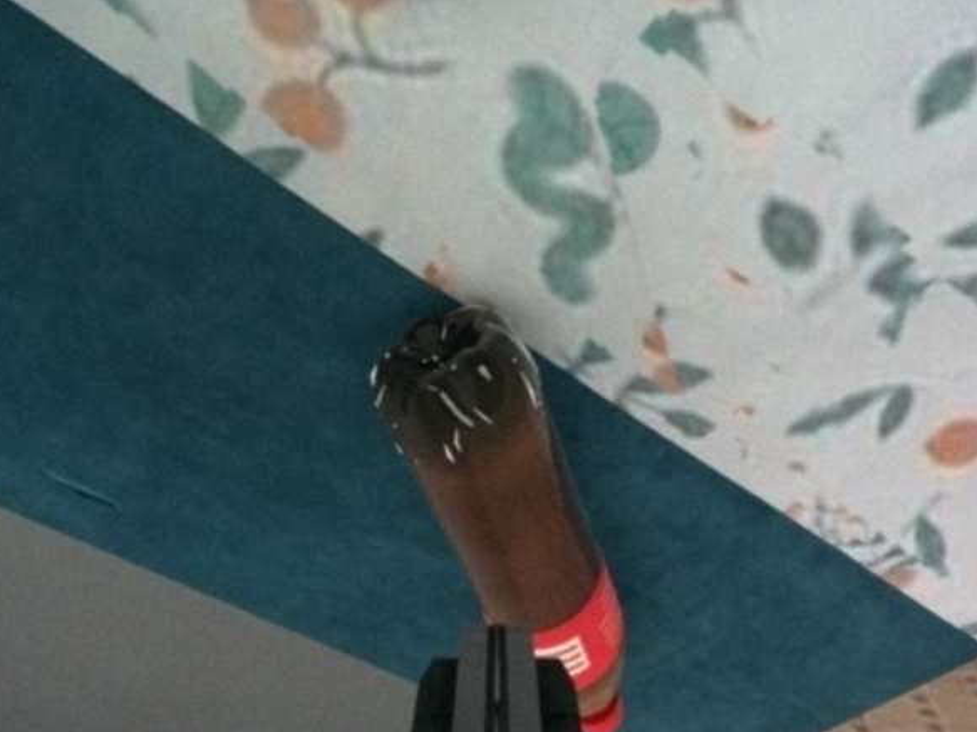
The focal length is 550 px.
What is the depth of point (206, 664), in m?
1.571
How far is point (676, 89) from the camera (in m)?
0.180
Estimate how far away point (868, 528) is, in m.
0.277
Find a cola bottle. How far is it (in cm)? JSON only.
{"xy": [441, 369], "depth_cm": 17.6}
